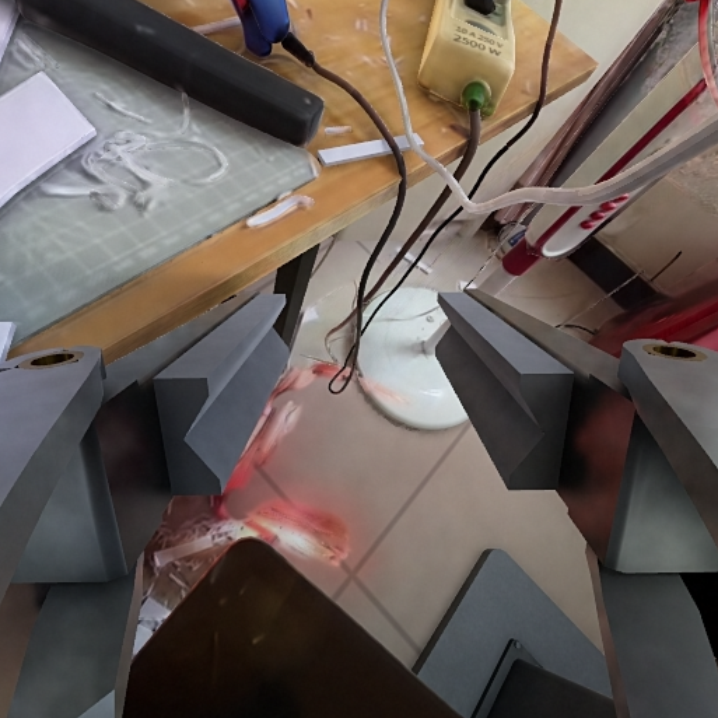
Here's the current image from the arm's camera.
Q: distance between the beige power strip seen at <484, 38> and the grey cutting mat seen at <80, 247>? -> 24.7 centimetres
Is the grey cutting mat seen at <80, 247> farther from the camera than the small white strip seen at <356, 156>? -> No
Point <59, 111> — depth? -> 15.3 centimetres
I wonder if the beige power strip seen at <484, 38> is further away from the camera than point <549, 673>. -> No
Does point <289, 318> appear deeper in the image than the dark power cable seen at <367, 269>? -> Yes
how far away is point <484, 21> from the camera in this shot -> 23.9 centimetres
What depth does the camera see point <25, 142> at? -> 14.4 centimetres
